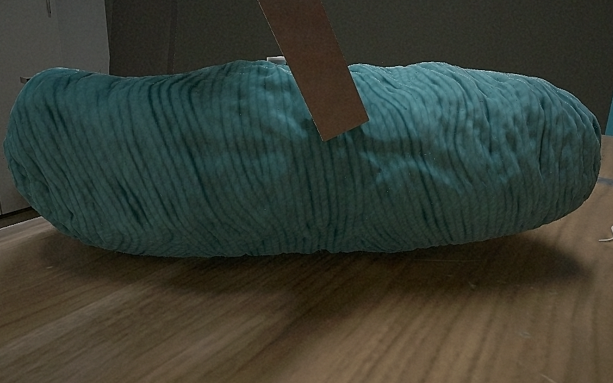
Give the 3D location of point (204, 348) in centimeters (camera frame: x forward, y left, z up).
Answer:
(18.7, 3.9, -6.1)

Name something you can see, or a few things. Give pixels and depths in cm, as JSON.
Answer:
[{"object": "teal yarn", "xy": [413, 159], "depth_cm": 21.1}]

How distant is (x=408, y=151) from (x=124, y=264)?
15.1 centimetres

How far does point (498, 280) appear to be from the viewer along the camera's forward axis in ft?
0.81

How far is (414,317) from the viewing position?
21.3cm

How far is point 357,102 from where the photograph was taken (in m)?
0.19

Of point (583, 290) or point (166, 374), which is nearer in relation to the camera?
point (166, 374)

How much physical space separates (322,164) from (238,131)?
38 millimetres

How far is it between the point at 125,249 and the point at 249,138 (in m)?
0.09

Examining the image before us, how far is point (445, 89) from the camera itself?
0.721ft

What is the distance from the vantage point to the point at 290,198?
0.21m

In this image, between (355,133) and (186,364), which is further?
(355,133)

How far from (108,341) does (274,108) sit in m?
0.12

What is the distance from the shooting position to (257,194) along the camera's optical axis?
20.7cm

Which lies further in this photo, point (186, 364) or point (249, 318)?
point (249, 318)

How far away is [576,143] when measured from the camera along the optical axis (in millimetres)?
230

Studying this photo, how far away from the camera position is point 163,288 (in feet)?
0.74

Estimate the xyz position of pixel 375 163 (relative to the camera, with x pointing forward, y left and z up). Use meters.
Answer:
(0.209, -0.030, 0.012)
